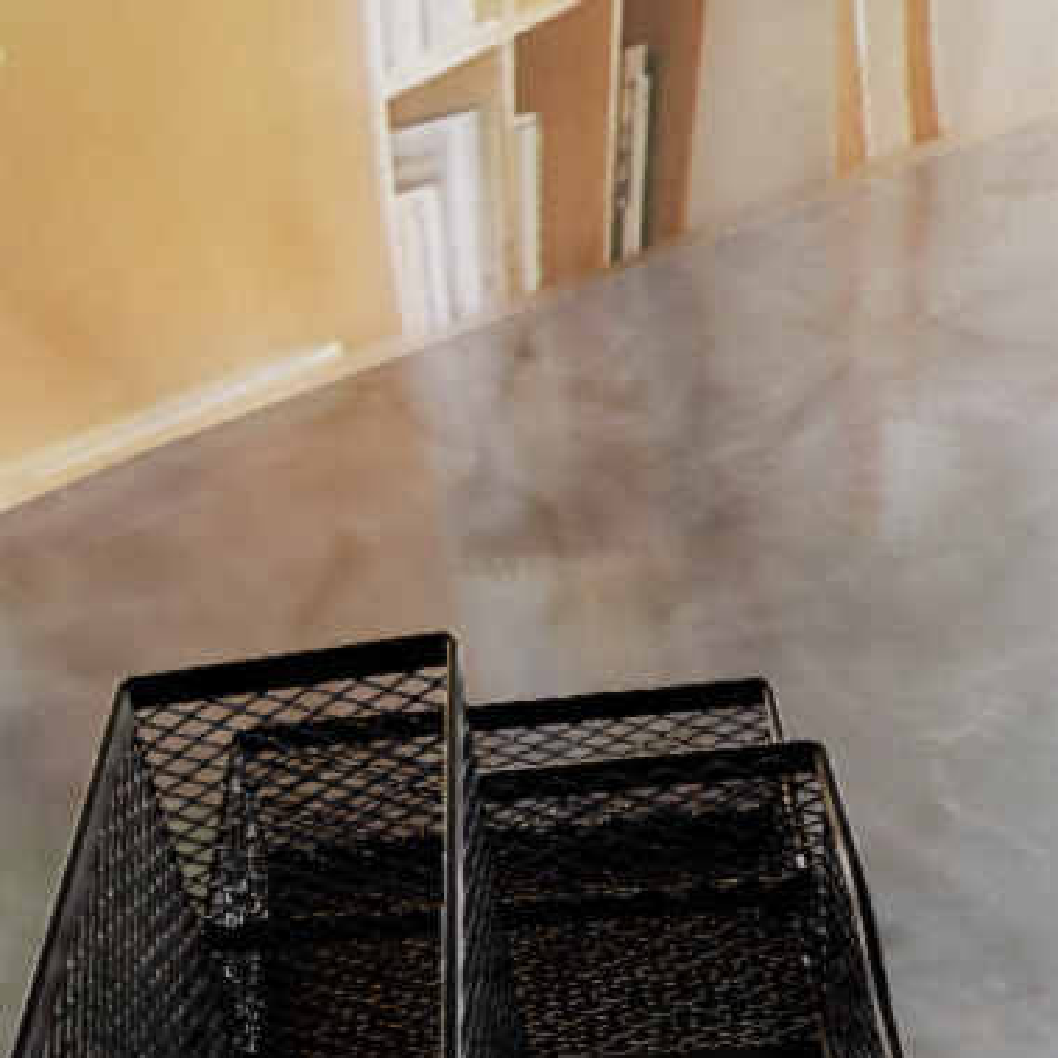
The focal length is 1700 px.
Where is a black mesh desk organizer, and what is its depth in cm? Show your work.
Position in the image: (484, 970)
Edge pixels: (61, 873), (864, 873)
Span in pixels = 864 - 61 = 803 px
Actual span ~ 11.5 cm
Depth = focal length * actual span / span in pixels = 1700 * 11.5 / 803 = 24.3 cm
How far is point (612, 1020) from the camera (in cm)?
29.0
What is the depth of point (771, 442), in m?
0.46
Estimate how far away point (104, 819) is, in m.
0.23
